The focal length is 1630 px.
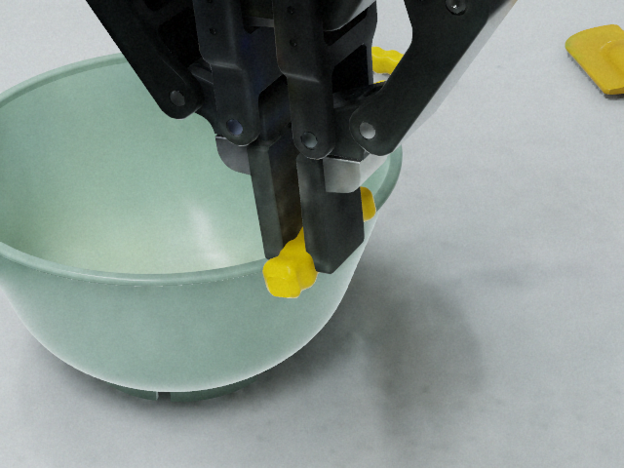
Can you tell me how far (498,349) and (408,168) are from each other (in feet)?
0.46

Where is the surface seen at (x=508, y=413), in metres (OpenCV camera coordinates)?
(0.072, 0.066, 0.600)

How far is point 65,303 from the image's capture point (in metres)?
0.55

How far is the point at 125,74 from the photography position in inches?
25.94

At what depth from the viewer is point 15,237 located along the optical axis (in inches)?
24.72

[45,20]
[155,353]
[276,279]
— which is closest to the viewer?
[276,279]

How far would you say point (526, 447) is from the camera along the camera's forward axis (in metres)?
0.58

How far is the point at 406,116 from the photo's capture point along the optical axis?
0.41 m

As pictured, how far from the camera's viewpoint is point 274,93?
1.476 feet

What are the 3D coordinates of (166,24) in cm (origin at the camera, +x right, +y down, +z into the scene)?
(-4.1, -5.9, 45.9)

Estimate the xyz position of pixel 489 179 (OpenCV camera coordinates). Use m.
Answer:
(0.081, -0.025, 0.739)

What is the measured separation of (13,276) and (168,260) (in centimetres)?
12.4

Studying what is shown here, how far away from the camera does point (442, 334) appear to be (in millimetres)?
641

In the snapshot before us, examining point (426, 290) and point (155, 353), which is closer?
point (155, 353)

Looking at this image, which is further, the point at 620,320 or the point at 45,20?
the point at 45,20

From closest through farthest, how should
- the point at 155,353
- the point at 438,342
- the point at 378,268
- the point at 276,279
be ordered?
the point at 276,279 < the point at 155,353 < the point at 438,342 < the point at 378,268

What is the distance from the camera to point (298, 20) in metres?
0.41

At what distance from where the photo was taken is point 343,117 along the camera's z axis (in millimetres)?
430

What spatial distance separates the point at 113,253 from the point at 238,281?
0.14 meters

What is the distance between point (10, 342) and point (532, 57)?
335 mm

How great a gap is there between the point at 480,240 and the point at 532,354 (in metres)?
0.08

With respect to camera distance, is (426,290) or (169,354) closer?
(169,354)

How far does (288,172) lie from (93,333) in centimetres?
13.0
